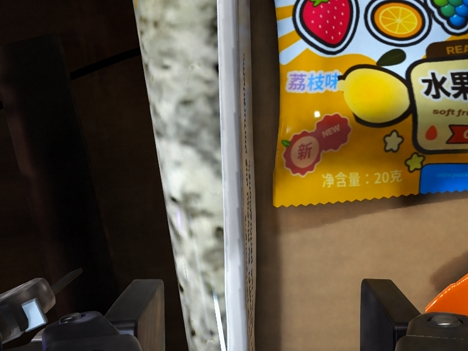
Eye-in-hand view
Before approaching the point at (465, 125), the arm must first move 6.4 cm to the right and 4.8 cm up.
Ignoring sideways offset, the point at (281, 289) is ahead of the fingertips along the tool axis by 6.4 cm.
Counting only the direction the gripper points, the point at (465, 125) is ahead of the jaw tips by 4.7 cm.
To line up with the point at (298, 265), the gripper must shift right.
